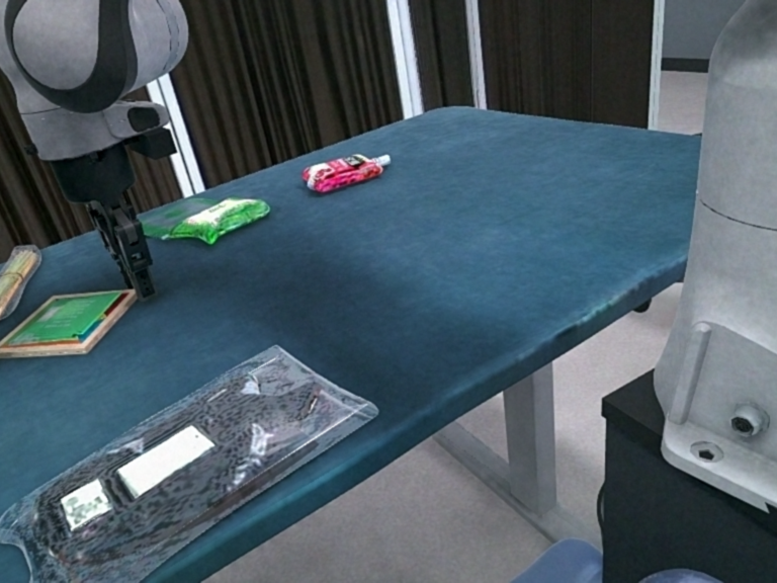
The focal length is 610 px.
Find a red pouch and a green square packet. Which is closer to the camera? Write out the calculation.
Red pouch: at (340, 169), depth ≈ 90.4 cm
Green square packet: at (65, 312), depth ≈ 67.8 cm
Depths: 67.8 < 90.4
Answer: green square packet
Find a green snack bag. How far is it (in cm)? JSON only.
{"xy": [224, 214], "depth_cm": 83.3}
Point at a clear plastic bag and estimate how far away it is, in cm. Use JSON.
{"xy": [119, 484], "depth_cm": 41.4}
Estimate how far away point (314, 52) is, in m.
1.33
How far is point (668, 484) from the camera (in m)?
0.41
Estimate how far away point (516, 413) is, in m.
1.10
